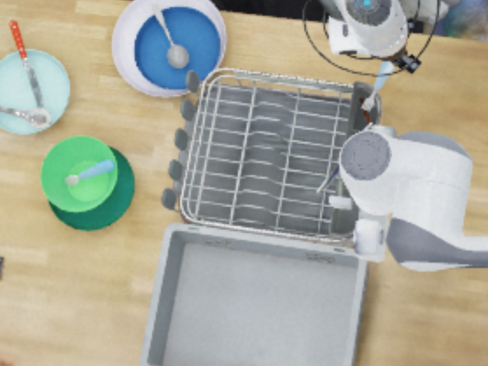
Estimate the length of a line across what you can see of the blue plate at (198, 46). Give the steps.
Physical span ≈ 18.4 cm
Edge pixels: (133, 49), (220, 49)
Apparent span = 220 - 133 = 87 px
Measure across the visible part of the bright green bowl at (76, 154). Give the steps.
Physical span ≈ 15.5 cm
Edge pixels: (78, 135), (78, 211)
Apparent span = 211 - 135 = 76 px
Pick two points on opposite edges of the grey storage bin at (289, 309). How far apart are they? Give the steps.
Physical span ≈ 39.9 cm
Edge pixels: (152, 297), (359, 329)
Apparent span = √((359 - 152)² + (329 - 297)²) = 209 px
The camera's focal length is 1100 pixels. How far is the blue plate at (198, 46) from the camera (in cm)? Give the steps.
Depth = focal length × physical span / apparent span = 1100 × 18.4 / 87 = 232.6 cm
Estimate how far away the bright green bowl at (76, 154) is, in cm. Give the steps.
Depth = focal length × physical span / apparent span = 1100 × 15.5 / 76 = 224.3 cm
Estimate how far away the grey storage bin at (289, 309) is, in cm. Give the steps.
Depth = focal length × physical span / apparent span = 1100 × 39.9 / 209 = 210.0 cm
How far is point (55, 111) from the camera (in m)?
2.32
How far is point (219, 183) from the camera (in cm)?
223.3
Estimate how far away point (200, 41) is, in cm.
232.0
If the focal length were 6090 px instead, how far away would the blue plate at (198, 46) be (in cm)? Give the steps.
Depth = focal length × physical span / apparent span = 6090 × 18.4 / 87 = 1288.0 cm
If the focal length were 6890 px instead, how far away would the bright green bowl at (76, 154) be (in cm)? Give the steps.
Depth = focal length × physical span / apparent span = 6890 × 15.5 / 76 = 1405.2 cm
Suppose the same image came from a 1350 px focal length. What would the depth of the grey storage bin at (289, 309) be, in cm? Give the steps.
Depth = focal length × physical span / apparent span = 1350 × 39.9 / 209 = 257.7 cm
